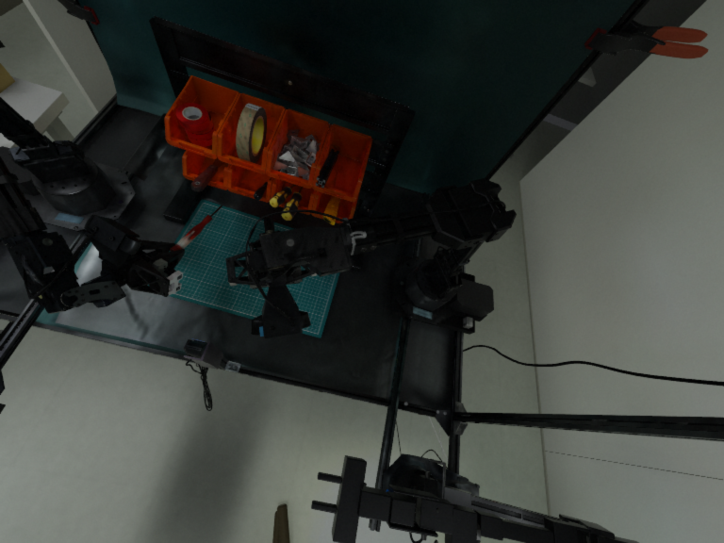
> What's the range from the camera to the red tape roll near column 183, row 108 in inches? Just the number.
23.8
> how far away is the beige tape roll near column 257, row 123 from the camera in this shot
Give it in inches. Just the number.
25.9
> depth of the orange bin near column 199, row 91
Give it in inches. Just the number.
26.3
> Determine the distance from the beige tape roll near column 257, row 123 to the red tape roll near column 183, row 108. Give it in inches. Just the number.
5.7
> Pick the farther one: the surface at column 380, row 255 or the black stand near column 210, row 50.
surface at column 380, row 255
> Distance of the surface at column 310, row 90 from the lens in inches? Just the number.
25.0
